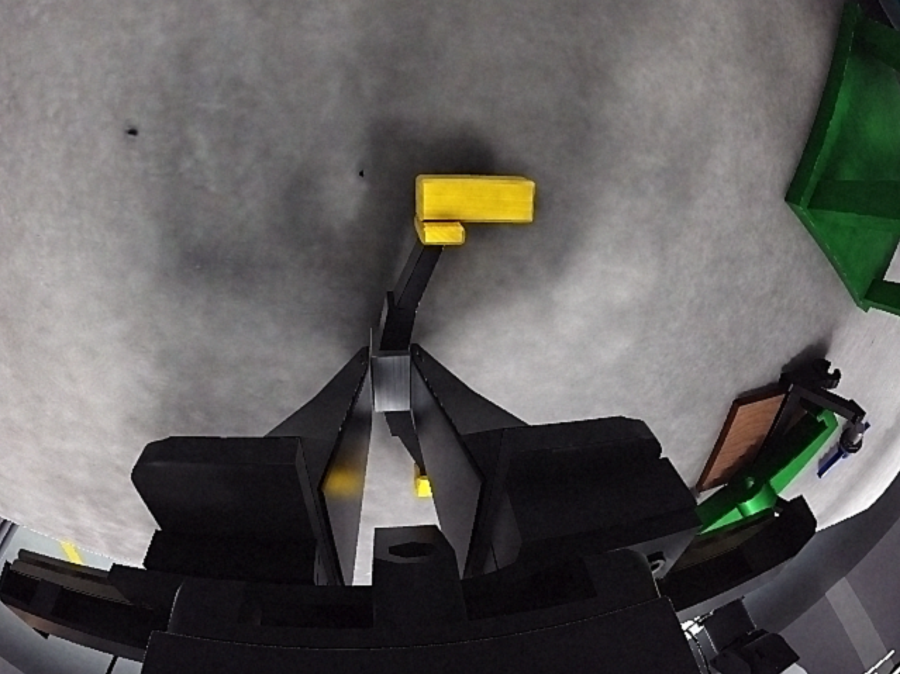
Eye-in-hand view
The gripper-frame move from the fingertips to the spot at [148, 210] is seven centimetres to the left, five centimetres up and one centimetre forward.
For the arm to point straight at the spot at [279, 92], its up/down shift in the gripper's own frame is eight centimetres up.
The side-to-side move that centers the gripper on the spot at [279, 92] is three centimetres to the left.
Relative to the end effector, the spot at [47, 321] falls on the left.
